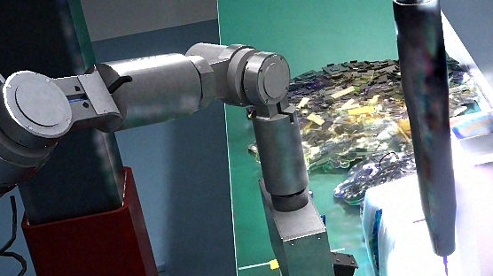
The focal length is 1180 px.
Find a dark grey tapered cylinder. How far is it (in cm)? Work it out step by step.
Position in the image: (417, 58)
Endpoints: (411, 139), (451, 134)
Size in pixels = √((451 − 411)² + (139 − 134)²) = 40 px
Real size ≈ 4.0 cm
Depth = focal length × real size / size in pixels = 1180 × 4.0 / 40 = 118.0 cm
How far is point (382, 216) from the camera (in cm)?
132.2
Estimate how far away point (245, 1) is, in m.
2.420
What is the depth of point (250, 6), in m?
2.382
